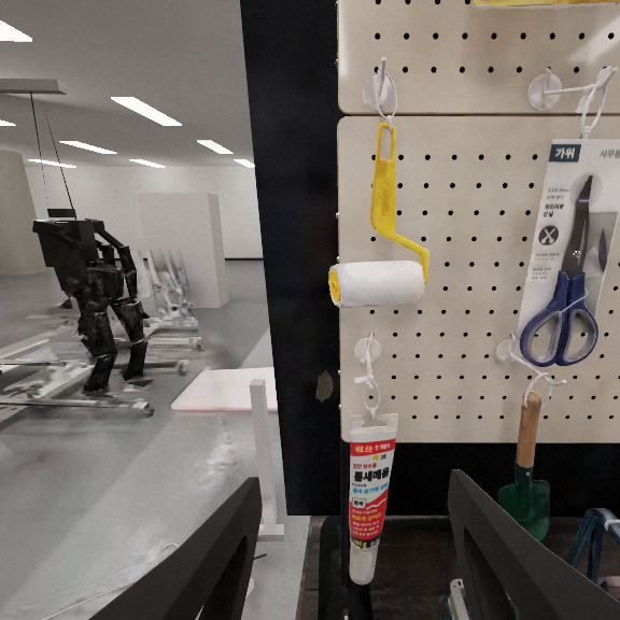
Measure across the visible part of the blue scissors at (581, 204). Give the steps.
Actual span ~ 24.2 cm
Edge pixels: (550, 365), (604, 88)
Apparent span = sqrt((604 - 550)**2 + (365 - 88)**2) = 282 px
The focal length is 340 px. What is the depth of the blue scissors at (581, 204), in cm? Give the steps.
Distance from the camera = focal length * actual span / apparent span = 340 * 24.2 / 282 = 29.2 cm
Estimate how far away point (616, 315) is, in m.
0.412
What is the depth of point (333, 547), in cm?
59.3
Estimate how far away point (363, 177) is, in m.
0.372
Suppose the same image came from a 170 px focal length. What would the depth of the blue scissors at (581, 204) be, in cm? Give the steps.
Distance from the camera = focal length * actual span / apparent span = 170 * 24.2 / 282 = 14.6 cm
